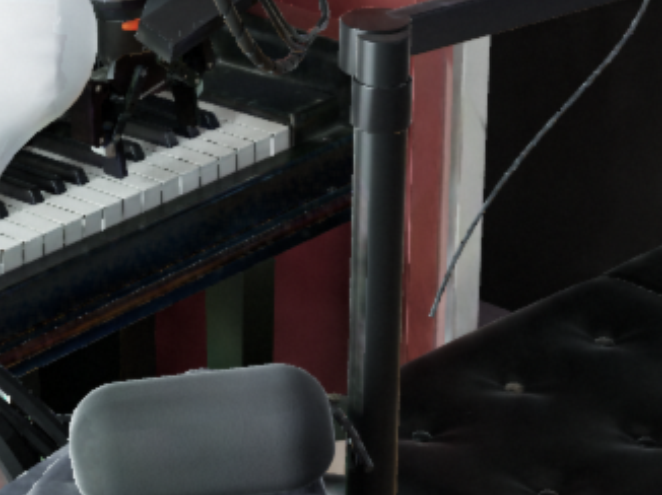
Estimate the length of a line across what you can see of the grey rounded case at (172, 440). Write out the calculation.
True size ≈ 14.5 cm
Edge pixels: (69, 453), (332, 421)
Size in the image = sqrt((332 - 69)^2 + (453 - 421)^2) = 265 px
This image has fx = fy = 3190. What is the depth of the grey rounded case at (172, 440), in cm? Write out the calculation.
Distance = focal length * true size / size in the image = 3190 * 14.5 / 265 = 174.5 cm
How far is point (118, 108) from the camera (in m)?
2.628
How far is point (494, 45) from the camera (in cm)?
401.9
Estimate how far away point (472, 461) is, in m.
2.750
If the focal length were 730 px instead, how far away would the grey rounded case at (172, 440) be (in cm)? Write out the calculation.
Distance = focal length * true size / size in the image = 730 * 14.5 / 265 = 39.9 cm
